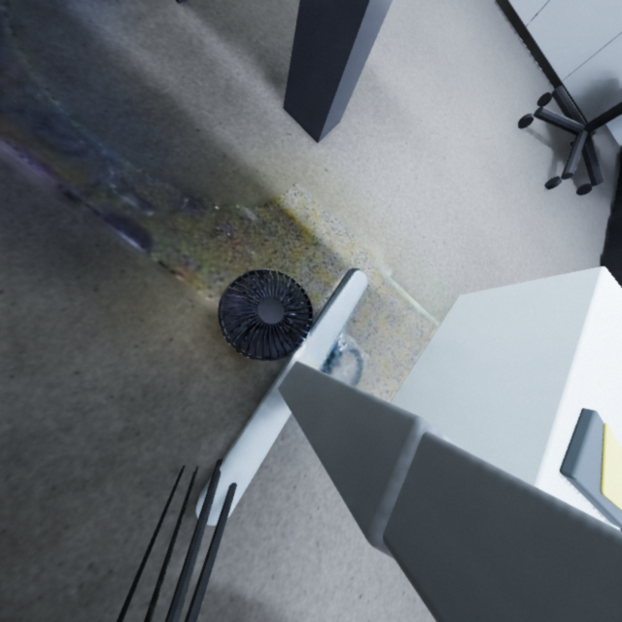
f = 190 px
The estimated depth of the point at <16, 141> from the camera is 38 cm.
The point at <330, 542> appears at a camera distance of 47 cm.
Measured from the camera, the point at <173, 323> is 43 cm away.
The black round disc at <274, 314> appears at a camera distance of 41 cm.
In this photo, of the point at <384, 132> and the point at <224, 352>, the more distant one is the point at <384, 132>.
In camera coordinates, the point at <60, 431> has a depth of 35 cm.
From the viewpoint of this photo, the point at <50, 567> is 32 cm away.
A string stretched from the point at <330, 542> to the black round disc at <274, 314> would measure 58 cm.
